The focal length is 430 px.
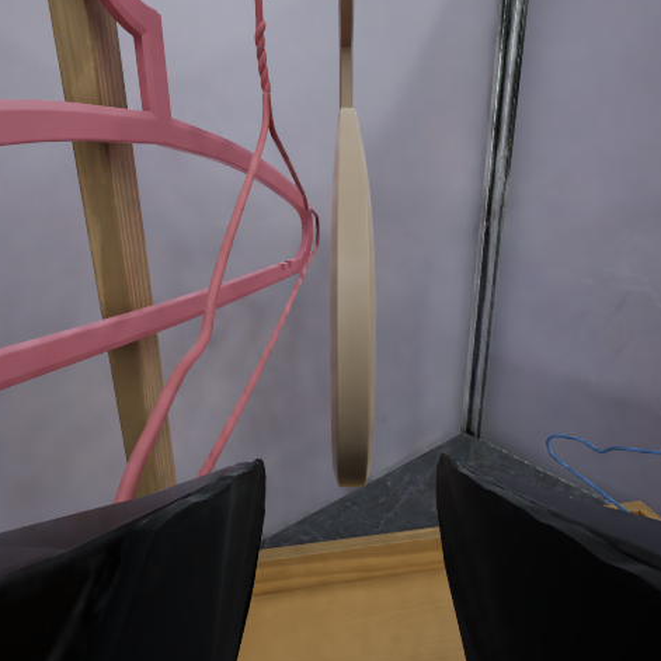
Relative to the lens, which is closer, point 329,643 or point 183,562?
point 183,562

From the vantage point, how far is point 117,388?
0.255 metres

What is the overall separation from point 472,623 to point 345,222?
0.068 m

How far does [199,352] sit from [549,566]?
0.381 ft

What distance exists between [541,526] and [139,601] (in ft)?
0.124

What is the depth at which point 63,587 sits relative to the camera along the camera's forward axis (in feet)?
0.101

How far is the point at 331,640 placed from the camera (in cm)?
43.0

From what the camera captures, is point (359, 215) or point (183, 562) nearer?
point (183, 562)

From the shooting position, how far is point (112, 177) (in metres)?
0.223

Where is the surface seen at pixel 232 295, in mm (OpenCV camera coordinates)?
(-70, -25, 313)

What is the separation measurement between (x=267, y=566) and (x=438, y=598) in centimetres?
19.2

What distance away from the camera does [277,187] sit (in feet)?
1.181

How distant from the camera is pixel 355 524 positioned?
0.585 m

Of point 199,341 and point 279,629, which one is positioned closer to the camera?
point 199,341

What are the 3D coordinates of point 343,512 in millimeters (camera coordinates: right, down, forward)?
(19, 258, 606)

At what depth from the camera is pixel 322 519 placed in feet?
1.950

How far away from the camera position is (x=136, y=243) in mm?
257
